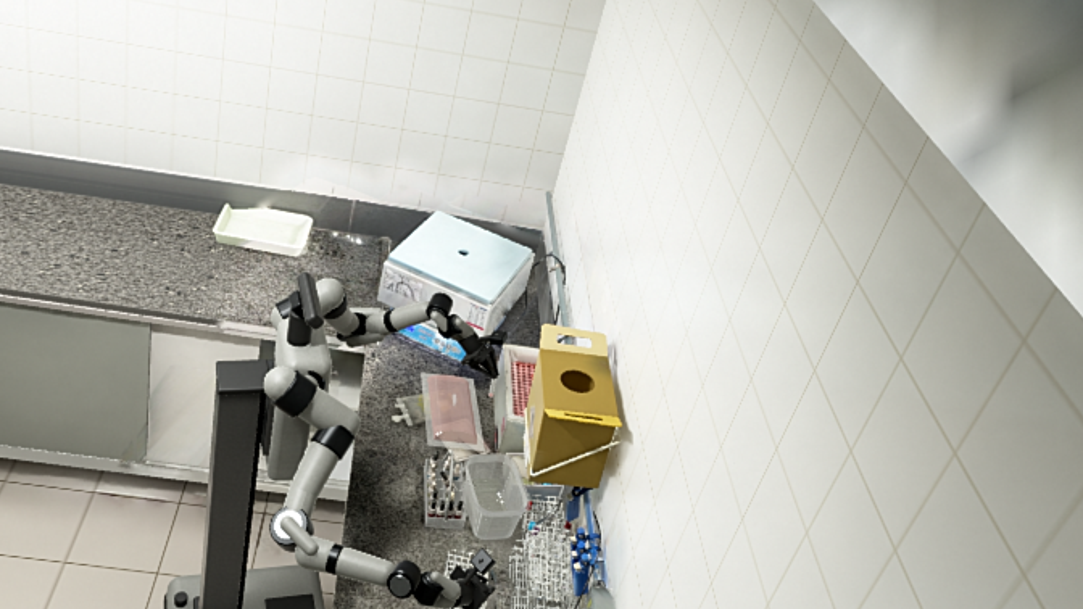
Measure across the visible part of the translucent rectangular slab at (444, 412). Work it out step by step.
True span ≈ 16.9 cm
Edge pixels: (425, 414), (478, 409)
Span in the image = √((478 − 425)² + (414 − 409)²) = 53 px
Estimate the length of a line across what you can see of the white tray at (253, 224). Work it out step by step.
True span ≈ 32.1 cm
Edge pixels: (217, 221), (307, 237)
Span in the image = √((307 − 217)² + (237 − 221)²) = 91 px
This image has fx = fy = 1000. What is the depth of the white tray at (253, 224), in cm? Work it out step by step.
Distance = focal length × true span / span in the image = 1000 × 32.1 / 91 = 352.7 cm
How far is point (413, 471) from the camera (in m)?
2.79
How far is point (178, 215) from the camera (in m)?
3.59
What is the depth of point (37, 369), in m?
3.27
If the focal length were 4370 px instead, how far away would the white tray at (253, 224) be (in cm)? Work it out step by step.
Distance = focal length × true span / span in the image = 4370 × 32.1 / 91 = 1541.5 cm
